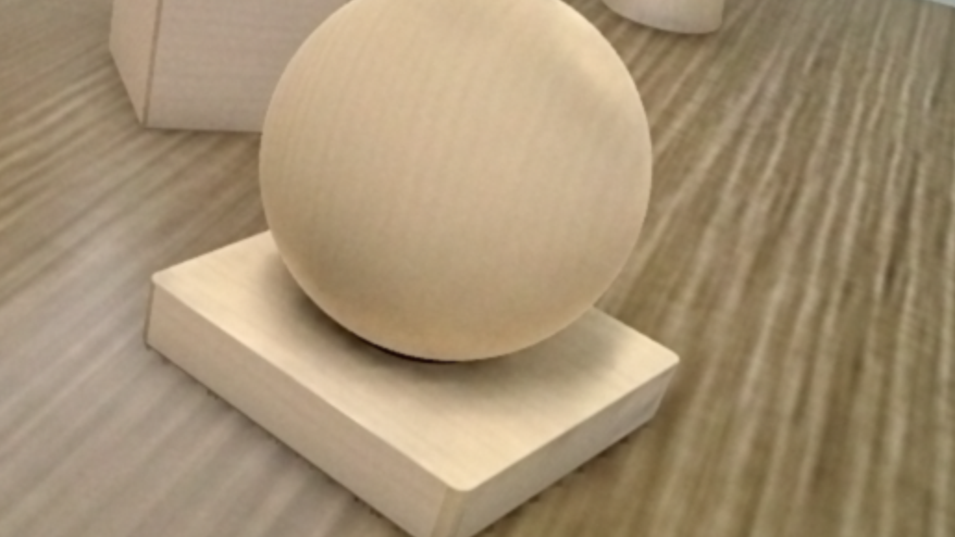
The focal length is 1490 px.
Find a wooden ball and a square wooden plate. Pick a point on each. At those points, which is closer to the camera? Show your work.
Wooden ball: at (415, 191), depth ≈ 14.2 cm
Square wooden plate: at (256, 334), depth ≈ 16.3 cm
Depths: 14.2 < 16.3
Closer: wooden ball
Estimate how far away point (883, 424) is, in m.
0.184
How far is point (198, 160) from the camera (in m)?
0.217
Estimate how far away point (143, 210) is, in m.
0.202
